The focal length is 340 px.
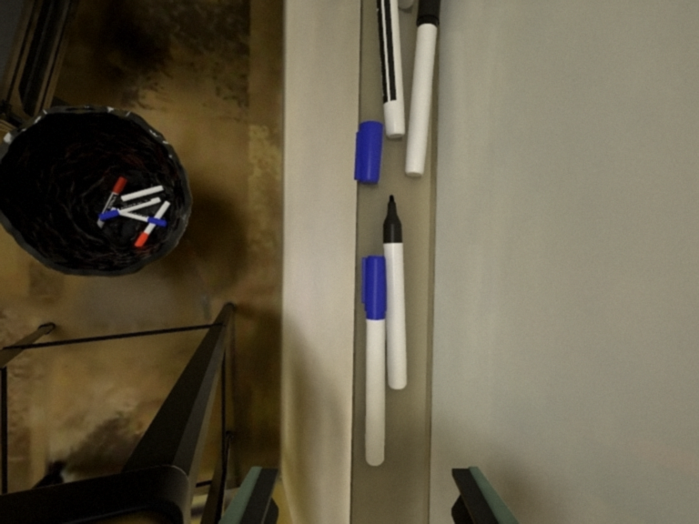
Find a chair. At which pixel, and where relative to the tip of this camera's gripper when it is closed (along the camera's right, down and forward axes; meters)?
(182, 416), offset (-0.205, 0.081, 0.235)

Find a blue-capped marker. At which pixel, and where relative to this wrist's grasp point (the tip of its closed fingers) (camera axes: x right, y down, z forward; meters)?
(377, 297), offset (0.011, -0.080, 0.048)

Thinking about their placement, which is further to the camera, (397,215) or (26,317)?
(26,317)

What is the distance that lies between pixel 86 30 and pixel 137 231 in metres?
0.501

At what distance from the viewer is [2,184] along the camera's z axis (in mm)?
561

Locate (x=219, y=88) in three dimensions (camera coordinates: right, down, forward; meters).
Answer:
(-0.360, -0.481, 0.936)

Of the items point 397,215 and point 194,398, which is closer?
point 397,215

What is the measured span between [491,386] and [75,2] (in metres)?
0.910

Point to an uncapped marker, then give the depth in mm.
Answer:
[398,302], 218 mm

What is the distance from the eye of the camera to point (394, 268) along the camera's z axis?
0.712 feet

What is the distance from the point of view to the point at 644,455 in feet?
0.383

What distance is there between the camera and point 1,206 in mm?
554

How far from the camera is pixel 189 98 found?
0.911 metres

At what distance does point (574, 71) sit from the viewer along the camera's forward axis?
0.140 meters

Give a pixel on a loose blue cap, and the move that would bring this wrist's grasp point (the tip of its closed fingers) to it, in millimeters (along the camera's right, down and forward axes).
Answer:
(370, 146), offset (6, -173, 40)

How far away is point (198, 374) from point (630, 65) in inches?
22.15

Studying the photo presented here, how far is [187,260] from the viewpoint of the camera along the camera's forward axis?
36.37 inches

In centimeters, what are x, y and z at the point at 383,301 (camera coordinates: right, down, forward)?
(2.2, 2.5, 21.5)

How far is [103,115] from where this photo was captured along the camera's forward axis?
59.9 cm

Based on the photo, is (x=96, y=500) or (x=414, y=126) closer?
(x=414, y=126)

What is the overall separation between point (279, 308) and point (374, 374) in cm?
83.3
